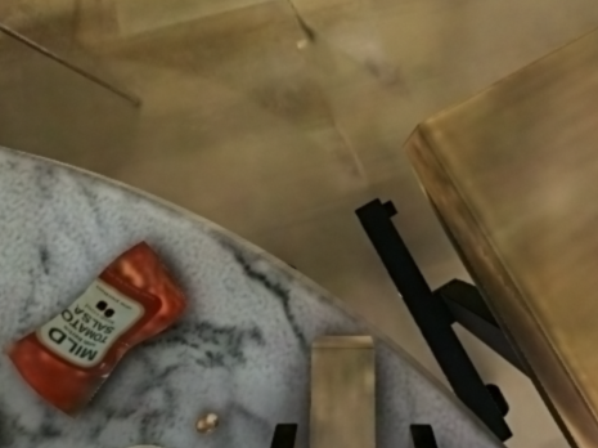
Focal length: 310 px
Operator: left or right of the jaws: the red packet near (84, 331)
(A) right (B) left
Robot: (B)
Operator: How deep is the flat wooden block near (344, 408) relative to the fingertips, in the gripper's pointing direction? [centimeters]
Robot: 1.5 cm
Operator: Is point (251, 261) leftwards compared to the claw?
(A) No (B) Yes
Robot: (B)
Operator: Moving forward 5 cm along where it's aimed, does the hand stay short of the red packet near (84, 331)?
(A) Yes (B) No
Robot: (B)
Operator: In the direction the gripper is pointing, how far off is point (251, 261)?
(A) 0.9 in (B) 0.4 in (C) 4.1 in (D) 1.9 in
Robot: (D)
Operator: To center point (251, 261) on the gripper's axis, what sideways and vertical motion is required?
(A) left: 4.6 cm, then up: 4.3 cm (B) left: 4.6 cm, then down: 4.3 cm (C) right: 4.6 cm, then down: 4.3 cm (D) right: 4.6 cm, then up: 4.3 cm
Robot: (A)
